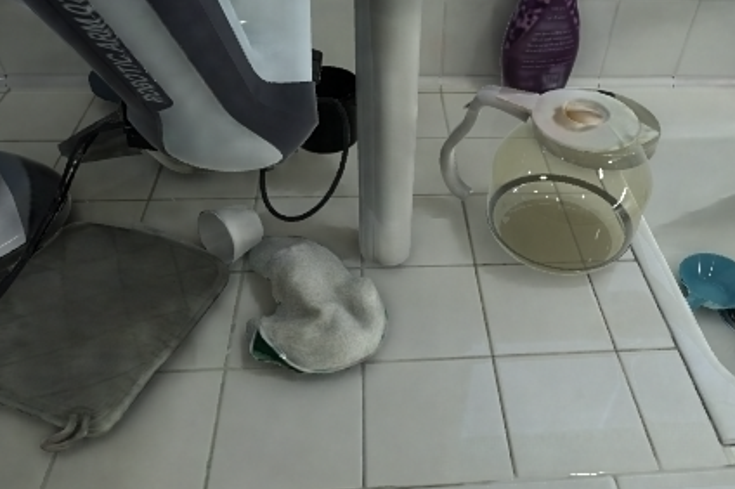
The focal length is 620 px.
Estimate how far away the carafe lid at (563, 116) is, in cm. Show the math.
Actual span ≈ 13.3 cm
Edges: (508, 105), (658, 135)
Apparent span = sqrt((658 - 508)^2 + (135 - 105)^2) = 153 px
Depth = focal length * actual span / apparent span = 620 * 13.3 / 153 = 53.9 cm
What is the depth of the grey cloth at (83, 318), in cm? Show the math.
Actual span ≈ 20.4 cm
Edges: (11, 408), (157, 228)
Apparent span = sqrt((157 - 11)^2 + (408 - 228)^2) = 232 px
Depth = focal length * actual span / apparent span = 620 * 20.4 / 232 = 54.5 cm
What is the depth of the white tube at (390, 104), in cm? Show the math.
Actual span ≈ 4.8 cm
Edges: (357, 104), (417, 104)
Apparent span = 417 - 357 = 60 px
Depth = focal length * actual span / apparent span = 620 * 4.8 / 60 = 49.6 cm
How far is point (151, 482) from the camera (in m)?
0.437
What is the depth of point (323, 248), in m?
0.591
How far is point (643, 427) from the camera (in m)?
0.492
